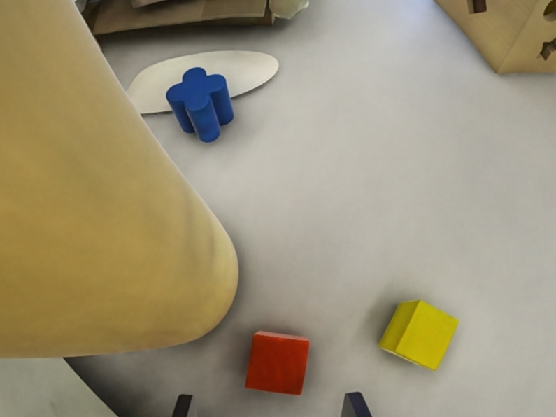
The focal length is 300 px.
The separation between the fingertips and the blue block at (193, 96) measures 184 millimeters.
Measured against the claw, the yellow block at (429, 326) lies right.
Depth-wise, along the approach, the red block at (289, 356) lies in front of the fingers by 25 millimeters.
The yellow block at (429, 326) appears at a camera distance of 130 millimeters.
Point (510, 12) lies ahead of the gripper tips, along the gripper axis, by 82 millimeters.
